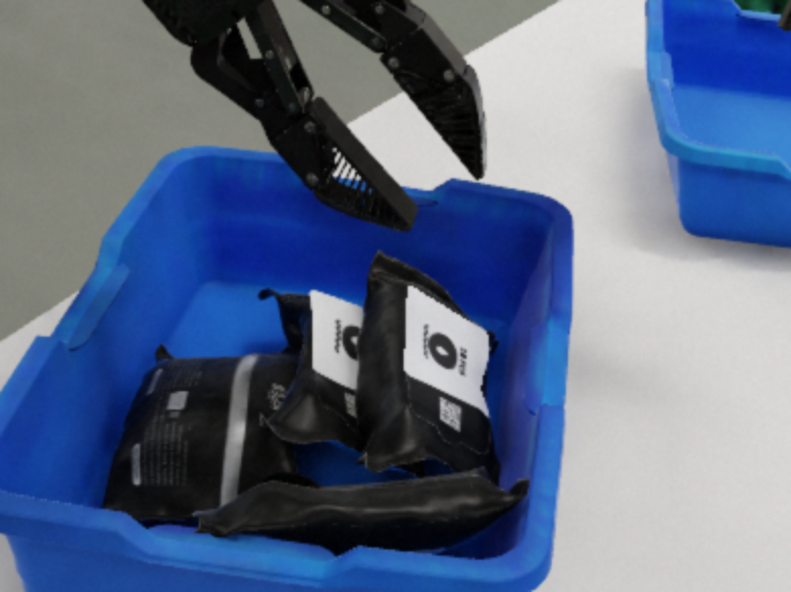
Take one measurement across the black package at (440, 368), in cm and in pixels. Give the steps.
Physical size: about 7.0 cm
Endpoints: (356, 368), (486, 368)
Size in pixels = 486 - 356 = 130 px
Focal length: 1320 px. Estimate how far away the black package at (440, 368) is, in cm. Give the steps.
Distance from the camera = focal length * physical size / size in pixels = 1320 * 7.0 / 130 = 71.1 cm
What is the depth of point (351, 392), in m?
0.655
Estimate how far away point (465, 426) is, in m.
0.636
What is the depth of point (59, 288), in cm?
212.4
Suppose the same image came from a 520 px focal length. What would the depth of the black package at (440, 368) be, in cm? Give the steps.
Distance from the camera = focal length * physical size / size in pixels = 520 * 7.0 / 130 = 28.0 cm
